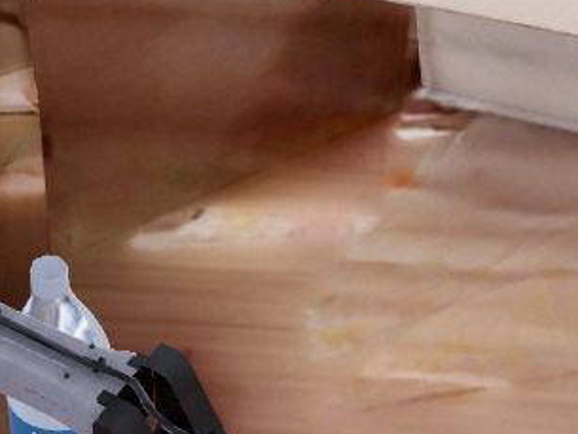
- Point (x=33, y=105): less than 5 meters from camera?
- yes
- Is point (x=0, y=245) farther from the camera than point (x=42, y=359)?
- yes
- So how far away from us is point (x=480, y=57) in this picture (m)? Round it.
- The depth is 3.0 meters.
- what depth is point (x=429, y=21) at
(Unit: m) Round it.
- That's 2.9 meters.
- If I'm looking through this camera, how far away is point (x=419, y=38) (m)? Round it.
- I'd say 3.0 meters.
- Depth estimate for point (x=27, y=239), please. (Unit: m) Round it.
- That's 2.7 meters.
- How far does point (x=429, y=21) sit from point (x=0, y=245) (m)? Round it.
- About 0.5 meters.
